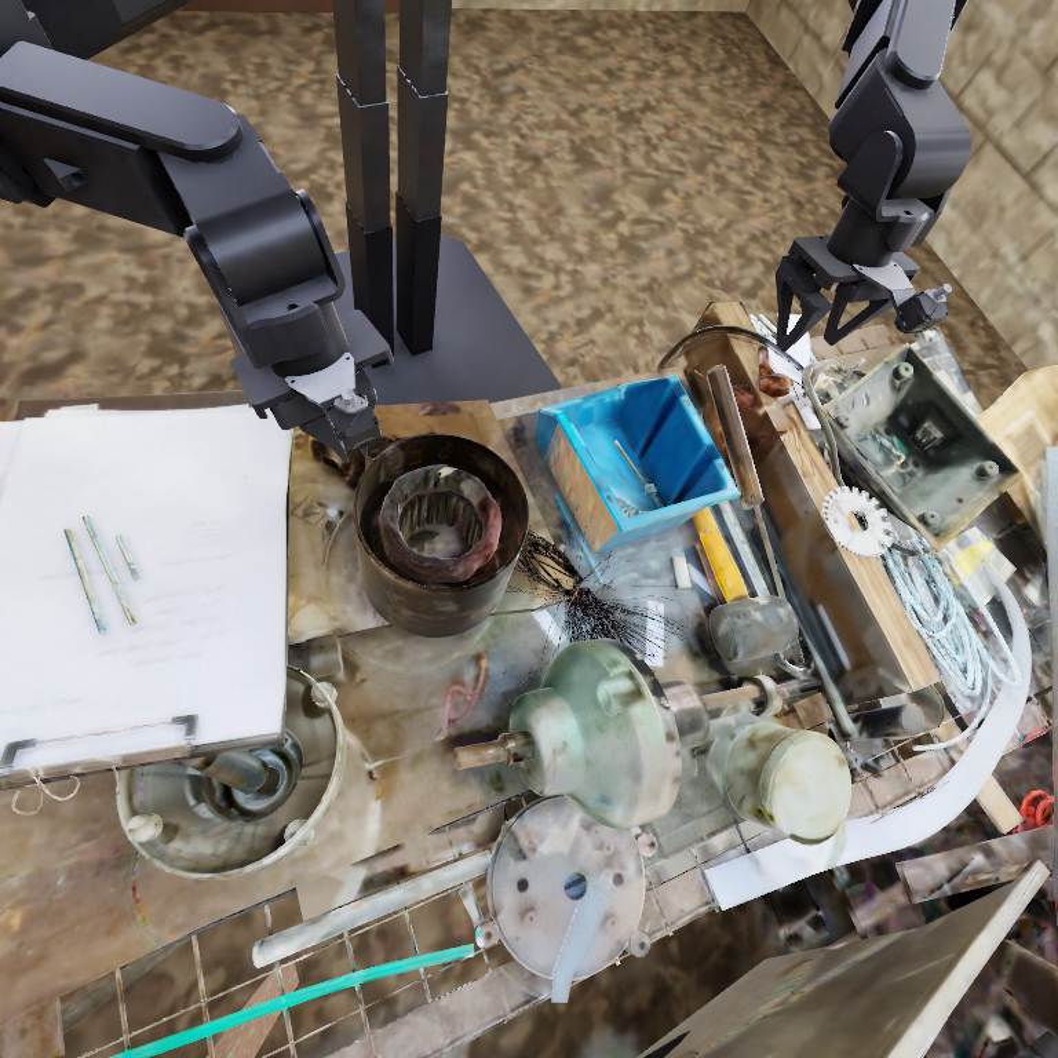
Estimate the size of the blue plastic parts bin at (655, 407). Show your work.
Actual size ≈ 17.0 cm
Opposite edges: (562, 491), (702, 421)
Apparent size = sqrt((702 - 562)^2 + (491 - 421)^2) = 157 px
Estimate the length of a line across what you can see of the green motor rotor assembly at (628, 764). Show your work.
Actual size ≈ 13.1 cm
Opposite edges: (616, 829), (647, 665)
Apparent size = sqrt((647 - 616)^2 + (829 - 665)^2) = 167 px
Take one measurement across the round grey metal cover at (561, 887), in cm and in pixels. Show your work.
Actual size ≈ 14.5 cm
Opposite edges: (487, 872), (643, 904)
Apparent size = sqrt((643 - 487)^2 + (904 - 872)^2) = 159 px
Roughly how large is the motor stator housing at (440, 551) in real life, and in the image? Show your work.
Actual size ≈ 19.3 cm
Opposite edges: (440, 434), (440, 637)
Apparent size = 637 - 434 = 203 px
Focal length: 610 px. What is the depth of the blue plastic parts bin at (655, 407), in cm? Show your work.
Depth = focal length * actual size / apparent size = 610 * 17.0 / 157 = 66.1 cm
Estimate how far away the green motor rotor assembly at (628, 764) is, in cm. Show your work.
Depth = focal length * actual size / apparent size = 610 * 13.1 / 167 = 47.9 cm
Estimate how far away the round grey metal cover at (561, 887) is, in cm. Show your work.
Depth = focal length * actual size / apparent size = 610 * 14.5 / 159 = 55.6 cm
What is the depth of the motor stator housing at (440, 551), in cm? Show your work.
Depth = focal length * actual size / apparent size = 610 * 19.3 / 203 = 58.0 cm
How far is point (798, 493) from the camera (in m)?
0.67
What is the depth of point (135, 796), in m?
0.46
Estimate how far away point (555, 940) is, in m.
0.53
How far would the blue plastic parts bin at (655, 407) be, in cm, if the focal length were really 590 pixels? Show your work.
Depth = focal length * actual size / apparent size = 590 * 17.0 / 157 = 63.9 cm
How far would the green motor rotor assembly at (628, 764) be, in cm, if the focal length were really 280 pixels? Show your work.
Depth = focal length * actual size / apparent size = 280 * 13.1 / 167 = 22.0 cm
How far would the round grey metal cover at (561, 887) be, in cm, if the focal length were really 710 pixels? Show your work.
Depth = focal length * actual size / apparent size = 710 * 14.5 / 159 = 64.7 cm
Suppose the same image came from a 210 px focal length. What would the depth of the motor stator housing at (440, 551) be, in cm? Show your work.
Depth = focal length * actual size / apparent size = 210 * 19.3 / 203 = 20.0 cm
